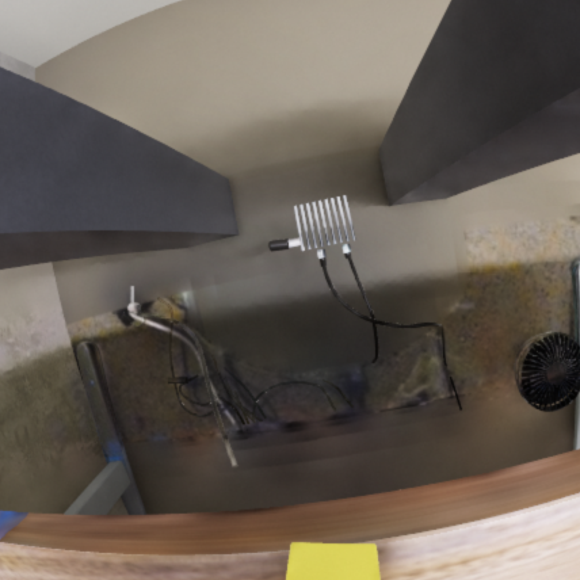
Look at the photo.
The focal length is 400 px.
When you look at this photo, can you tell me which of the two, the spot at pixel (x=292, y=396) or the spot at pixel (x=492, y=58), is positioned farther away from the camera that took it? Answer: spot at pixel (x=292, y=396)
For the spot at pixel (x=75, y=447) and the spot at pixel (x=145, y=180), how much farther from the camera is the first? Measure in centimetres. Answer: 45.3
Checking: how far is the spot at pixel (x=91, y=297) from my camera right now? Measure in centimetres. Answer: 103.2
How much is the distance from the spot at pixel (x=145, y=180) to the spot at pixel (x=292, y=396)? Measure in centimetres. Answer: 68.0
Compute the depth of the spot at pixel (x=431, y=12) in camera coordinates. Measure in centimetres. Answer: 84.3
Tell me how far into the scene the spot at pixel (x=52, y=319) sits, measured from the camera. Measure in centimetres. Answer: 99.4
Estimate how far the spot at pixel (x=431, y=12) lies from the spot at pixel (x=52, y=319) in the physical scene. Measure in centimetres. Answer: 128.6
